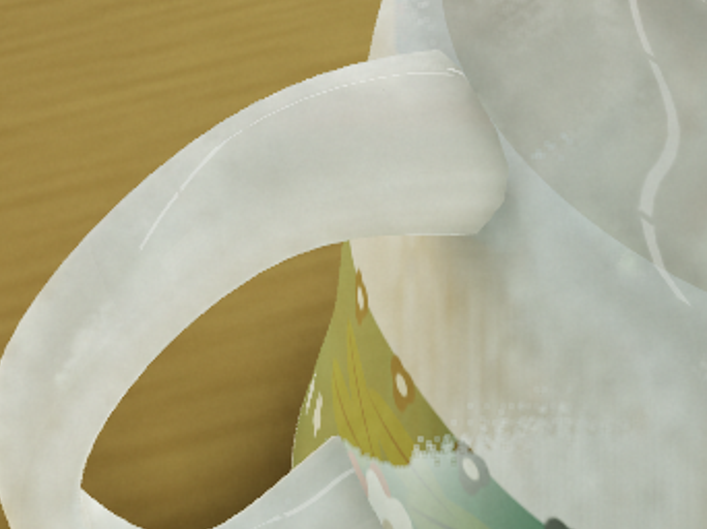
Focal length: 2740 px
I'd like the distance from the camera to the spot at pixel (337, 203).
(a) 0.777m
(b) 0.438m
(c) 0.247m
c
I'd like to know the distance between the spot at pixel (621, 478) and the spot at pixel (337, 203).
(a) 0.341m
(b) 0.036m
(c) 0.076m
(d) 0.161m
b
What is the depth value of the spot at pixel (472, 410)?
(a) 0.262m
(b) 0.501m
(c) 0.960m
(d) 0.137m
a
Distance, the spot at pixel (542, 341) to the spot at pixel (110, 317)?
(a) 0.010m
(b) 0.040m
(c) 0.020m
b
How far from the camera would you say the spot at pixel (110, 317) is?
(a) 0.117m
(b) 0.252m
b
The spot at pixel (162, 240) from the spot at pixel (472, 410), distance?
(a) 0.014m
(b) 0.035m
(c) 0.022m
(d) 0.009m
b
